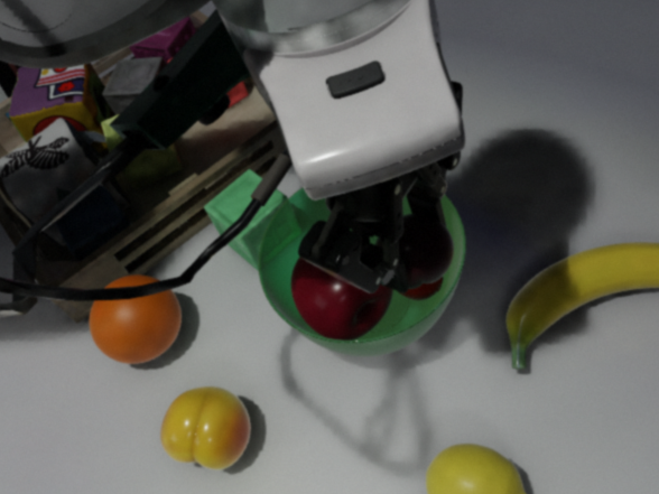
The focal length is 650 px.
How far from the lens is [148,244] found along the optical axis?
1.916 ft

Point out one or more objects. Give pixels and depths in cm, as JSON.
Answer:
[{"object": "yellow fruit", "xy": [189, 432], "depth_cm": 44.2}, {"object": "yellow banana", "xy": [636, 261], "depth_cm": 46.6}]

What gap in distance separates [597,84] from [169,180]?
43.0 cm

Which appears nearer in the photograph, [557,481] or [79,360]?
[557,481]

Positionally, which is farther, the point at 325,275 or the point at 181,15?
the point at 325,275

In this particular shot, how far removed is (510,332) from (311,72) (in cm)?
29.8

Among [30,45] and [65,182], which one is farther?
[65,182]

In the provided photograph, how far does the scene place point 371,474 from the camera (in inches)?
18.01

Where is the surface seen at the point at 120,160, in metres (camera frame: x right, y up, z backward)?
(-0.099, 0.041, -0.308)

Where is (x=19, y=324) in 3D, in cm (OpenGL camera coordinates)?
(-28.6, -7.1, -60.0)

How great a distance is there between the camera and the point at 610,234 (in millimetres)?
524

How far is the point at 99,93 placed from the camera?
2.270ft

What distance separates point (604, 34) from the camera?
65.4cm

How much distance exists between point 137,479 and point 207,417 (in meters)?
0.097

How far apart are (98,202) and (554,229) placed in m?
0.403

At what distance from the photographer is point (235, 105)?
0.704 meters

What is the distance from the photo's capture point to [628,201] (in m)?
0.539

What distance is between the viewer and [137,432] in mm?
513
